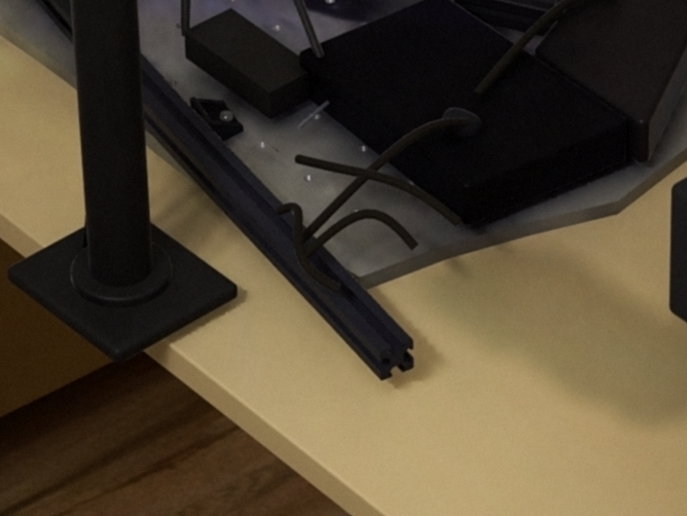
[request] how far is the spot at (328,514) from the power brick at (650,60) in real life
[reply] About 0.95 m apart.
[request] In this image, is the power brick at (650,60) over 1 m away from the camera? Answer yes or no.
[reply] yes
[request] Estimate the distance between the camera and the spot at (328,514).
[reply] It's about 3.30 m away.
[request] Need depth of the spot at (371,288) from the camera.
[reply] Looks like 2.34 m.
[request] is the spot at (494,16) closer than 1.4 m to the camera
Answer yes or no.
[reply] no
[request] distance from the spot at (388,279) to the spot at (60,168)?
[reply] It comes to 0.21 m.
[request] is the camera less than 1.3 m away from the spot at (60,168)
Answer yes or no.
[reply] no
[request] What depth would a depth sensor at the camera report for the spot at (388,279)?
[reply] That's 2.35 m.
